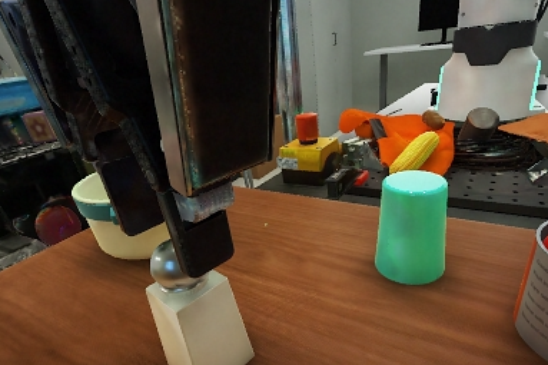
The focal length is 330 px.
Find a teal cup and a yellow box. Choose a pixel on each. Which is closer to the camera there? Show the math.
Teal cup: pixel (412, 198), depth ≈ 20.0 cm
Yellow box: pixel (308, 168), depth ≈ 51.3 cm
Compare the depths: 20.0 < 51.3
Closer: teal cup
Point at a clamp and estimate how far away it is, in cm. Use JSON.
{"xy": [346, 176], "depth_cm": 44.7}
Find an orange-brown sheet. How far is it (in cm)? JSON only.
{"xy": [544, 132], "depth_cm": 45.3}
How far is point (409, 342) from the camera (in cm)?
18.5
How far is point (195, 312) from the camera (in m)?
0.151
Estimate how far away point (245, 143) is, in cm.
9.3
